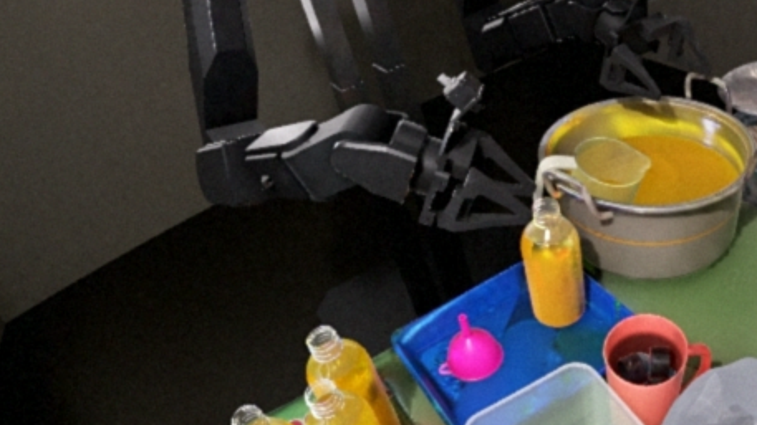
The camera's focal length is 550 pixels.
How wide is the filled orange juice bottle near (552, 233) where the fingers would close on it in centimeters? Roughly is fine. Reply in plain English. Measured across, the filled orange juice bottle near (552, 233) comes to 6 cm.
